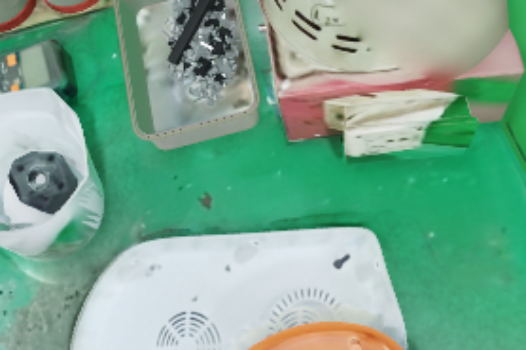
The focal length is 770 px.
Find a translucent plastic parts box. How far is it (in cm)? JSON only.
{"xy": [171, 10], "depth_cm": 83.6}
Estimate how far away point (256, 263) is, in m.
0.706
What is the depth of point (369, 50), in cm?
60.2
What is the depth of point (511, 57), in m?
0.630
